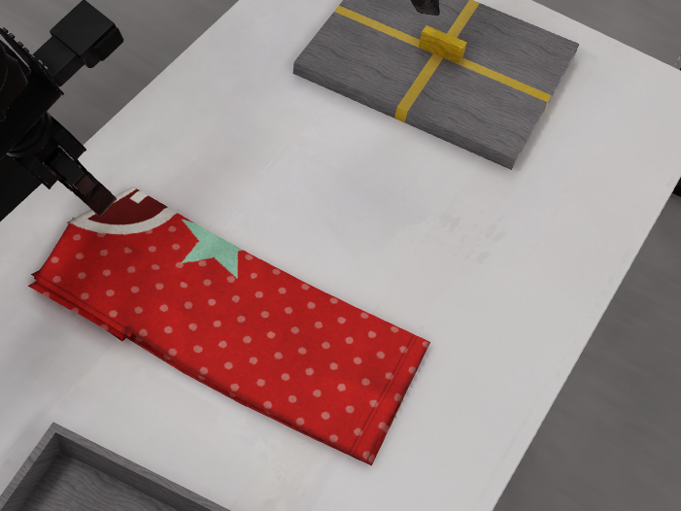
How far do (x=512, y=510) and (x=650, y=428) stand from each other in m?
0.323

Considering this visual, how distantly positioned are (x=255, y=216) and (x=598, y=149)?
437 millimetres

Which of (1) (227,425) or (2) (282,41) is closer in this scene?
(1) (227,425)

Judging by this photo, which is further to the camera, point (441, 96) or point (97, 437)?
point (441, 96)

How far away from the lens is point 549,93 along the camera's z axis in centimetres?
131.7

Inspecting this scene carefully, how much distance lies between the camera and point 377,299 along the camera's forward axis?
1129 mm

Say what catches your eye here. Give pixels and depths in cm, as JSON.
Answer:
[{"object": "lid", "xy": [464, 84], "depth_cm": 131.0}]

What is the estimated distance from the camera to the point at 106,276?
42.70 inches

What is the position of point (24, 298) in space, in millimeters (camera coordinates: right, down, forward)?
(-326, 45, 1079)

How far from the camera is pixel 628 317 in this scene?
82.00 inches

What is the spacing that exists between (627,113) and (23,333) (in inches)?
30.81

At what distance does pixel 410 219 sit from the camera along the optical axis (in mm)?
1200

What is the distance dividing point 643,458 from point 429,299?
3.089 feet

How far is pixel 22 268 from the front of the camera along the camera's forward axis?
110.0cm

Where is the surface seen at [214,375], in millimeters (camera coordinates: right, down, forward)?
(-125, 119, 1041)

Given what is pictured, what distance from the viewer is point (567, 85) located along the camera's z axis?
1359mm

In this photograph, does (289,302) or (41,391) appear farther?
(289,302)

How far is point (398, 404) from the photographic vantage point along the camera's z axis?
1.051 metres
